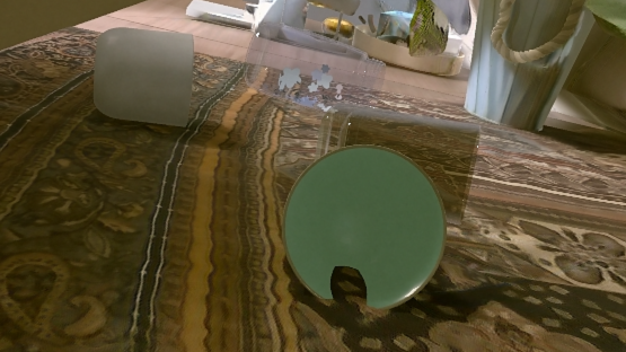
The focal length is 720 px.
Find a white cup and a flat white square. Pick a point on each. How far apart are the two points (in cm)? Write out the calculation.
White cup: at (135, 76), depth: about 50.4 cm
Flat white square: at (202, 8), depth: about 110.9 cm
Difference across the image: about 22.3 cm
Depth difference = 110.9 - 50.4 = 60.5 cm
Total distance = sqrt(difference across the image^2 + depth difference^2) = sqrt(22.3^2 + 60.5^2) = 64.5 cm
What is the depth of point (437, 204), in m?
0.363
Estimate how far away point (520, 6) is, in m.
0.797
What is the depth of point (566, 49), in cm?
82.0
